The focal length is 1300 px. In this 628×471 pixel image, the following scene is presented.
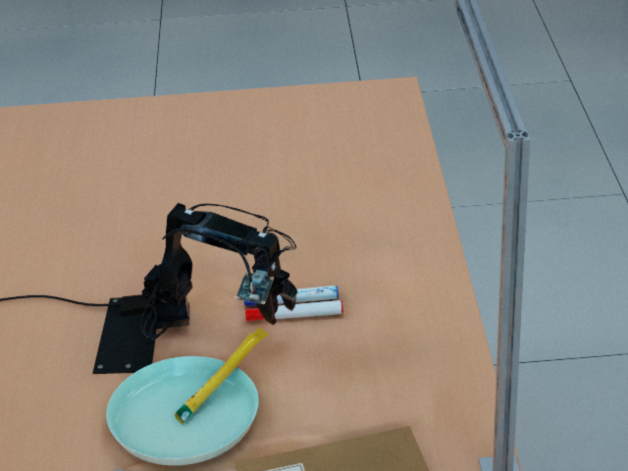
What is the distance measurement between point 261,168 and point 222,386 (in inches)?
20.28

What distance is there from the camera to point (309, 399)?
1599 millimetres

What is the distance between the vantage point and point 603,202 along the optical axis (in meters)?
3.211

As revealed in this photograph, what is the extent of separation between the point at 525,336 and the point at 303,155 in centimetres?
94.3

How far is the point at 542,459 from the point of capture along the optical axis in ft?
8.215

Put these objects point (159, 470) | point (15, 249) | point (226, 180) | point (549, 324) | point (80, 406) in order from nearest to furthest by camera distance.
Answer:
point (159, 470) → point (80, 406) → point (15, 249) → point (226, 180) → point (549, 324)

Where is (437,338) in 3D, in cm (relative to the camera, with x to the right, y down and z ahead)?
(16.0, 13.3, 168.3)

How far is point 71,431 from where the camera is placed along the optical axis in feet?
5.171

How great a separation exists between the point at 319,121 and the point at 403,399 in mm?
695

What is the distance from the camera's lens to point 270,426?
5.133 ft

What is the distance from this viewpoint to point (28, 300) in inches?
70.65

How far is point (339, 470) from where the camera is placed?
1.491 meters

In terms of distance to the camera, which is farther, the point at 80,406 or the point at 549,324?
the point at 549,324

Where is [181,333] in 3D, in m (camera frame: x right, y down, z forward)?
(-0.175, 0.129, 1.719)

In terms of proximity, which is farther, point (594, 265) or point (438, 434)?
point (594, 265)

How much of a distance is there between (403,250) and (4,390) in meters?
0.581

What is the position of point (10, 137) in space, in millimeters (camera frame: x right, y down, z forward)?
(-503, -162, 2163)

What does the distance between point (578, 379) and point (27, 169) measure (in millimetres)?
1241

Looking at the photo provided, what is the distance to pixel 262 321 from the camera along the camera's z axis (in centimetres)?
173.1

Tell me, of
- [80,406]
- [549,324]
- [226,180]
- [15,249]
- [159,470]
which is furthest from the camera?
[549,324]

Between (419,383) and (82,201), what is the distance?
0.658m

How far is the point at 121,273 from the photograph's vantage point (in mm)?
1836
